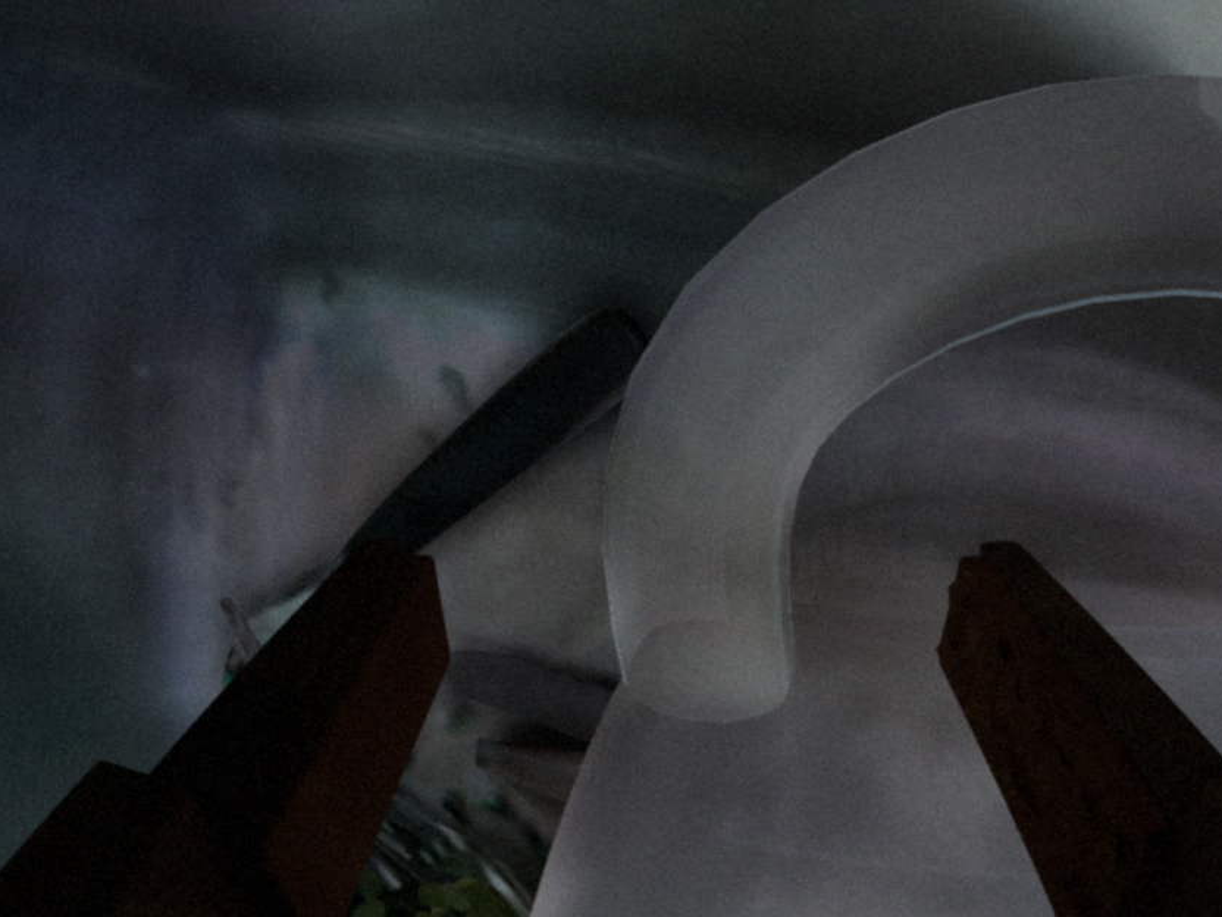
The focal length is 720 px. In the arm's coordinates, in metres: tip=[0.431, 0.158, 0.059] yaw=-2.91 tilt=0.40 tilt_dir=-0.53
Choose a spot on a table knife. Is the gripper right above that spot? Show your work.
Table knife: pixel (485, 684)
Going straight down, the gripper lands at: (735, 567)
Error right in the picture ~ -0.075 m
Error up in the picture ~ -0.052 m
Picture right, in the arm's axes = (cos(yaw), sin(yaw)) = (cos(-2.91), sin(-2.91)) = (-0.973, -0.230)
Picture up, in the arm's axes = (-sin(yaw), cos(yaw)) = (0.230, -0.973)
Move = error right * picture right + error up * picture up = -0.075 * (-0.973, -0.230) + (-0.052) * (0.230, -0.973) = (0.061, 0.068) m
Target = tip + move = (0.431, 0.158) + (0.061, 0.068) = (0.492, 0.226) m
Length of the move = sqrt(0.061**2 + 0.068**2) = 0.091 m
Lined up (within 0.02 m)? 0.091 >= 0.02, so no
